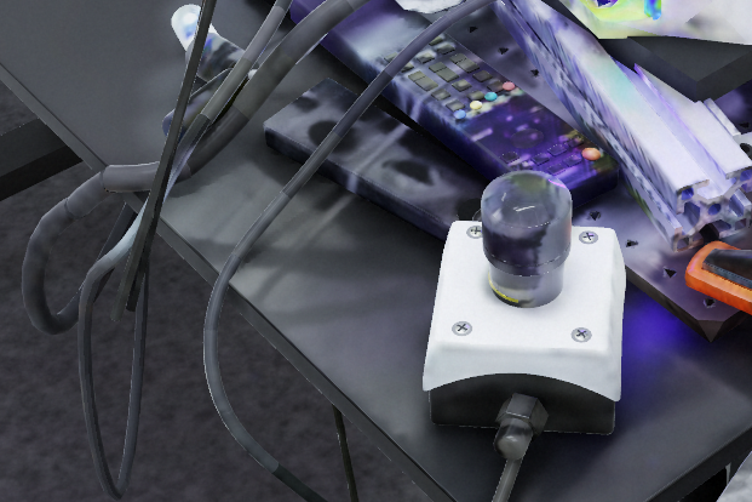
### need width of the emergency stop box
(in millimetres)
78

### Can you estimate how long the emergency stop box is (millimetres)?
115

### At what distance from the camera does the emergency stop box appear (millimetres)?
663

